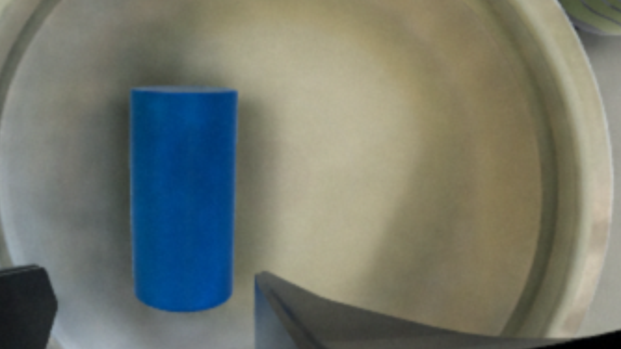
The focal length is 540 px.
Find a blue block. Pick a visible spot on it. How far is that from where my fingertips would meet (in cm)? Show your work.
Where the fingertips would meet: at (149, 289), depth ≈ 9.8 cm
Blue block: at (199, 262), depth ≈ 13.9 cm
Ahead = object depth − fingertip depth = 13.9 − 9.8 = 4.1 cm
Right of the fingertips ≈ 0.6 cm
Down from the fingertips ≈ 0.4 cm
Distance = √(ahead² + right² + down²) = √(4.1² + 0.6² + 0.4²) = 4.2 cm
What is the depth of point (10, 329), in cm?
7.8
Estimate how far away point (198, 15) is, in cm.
15.2
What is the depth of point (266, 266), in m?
0.163
